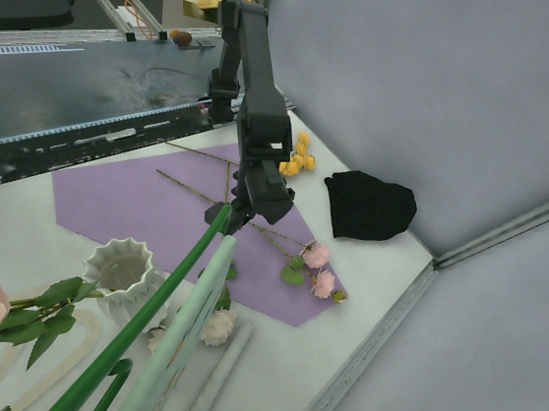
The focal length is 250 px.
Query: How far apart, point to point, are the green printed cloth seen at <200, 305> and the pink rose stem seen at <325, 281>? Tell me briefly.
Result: roughly 39.7 centimeters
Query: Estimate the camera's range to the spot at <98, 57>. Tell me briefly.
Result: The camera is 84.0 centimeters from the spot at <98, 57>.
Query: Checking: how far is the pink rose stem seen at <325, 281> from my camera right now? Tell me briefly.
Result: The depth is 55.5 centimeters.
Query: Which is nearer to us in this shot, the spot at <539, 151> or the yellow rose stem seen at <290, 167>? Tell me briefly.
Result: The spot at <539, 151> is nearer.
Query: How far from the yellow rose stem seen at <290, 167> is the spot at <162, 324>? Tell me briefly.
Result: Close to 47.8 centimeters.
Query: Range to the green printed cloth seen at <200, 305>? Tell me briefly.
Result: Roughly 20.9 centimeters.
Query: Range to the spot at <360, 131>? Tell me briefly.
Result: Roughly 77.8 centimeters from the viewpoint.
